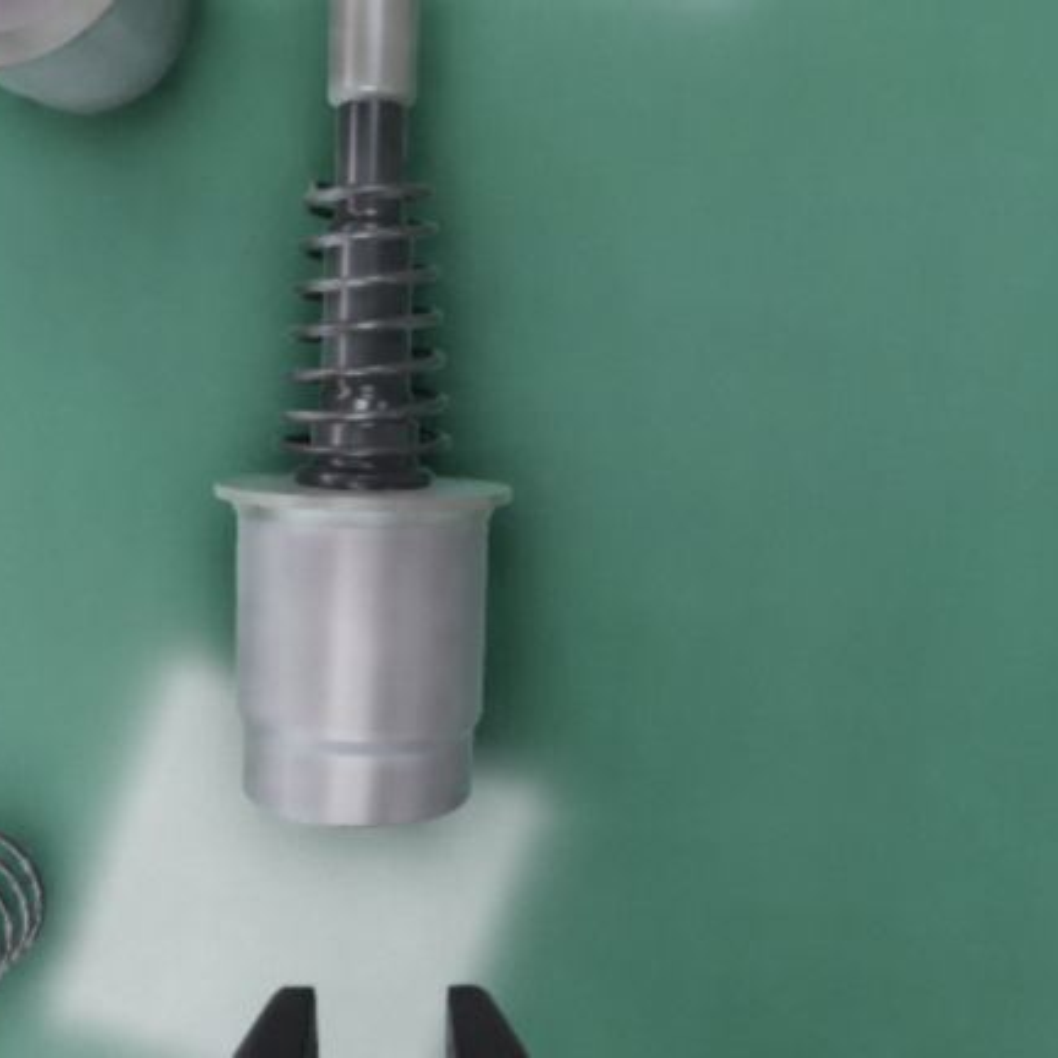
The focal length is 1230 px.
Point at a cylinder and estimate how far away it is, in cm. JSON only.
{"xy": [390, 735], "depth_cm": 11.8}
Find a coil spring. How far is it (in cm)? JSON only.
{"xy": [304, 449], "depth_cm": 12.2}
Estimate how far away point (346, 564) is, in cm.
11.5
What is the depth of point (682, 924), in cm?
14.5
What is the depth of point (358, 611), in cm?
11.6
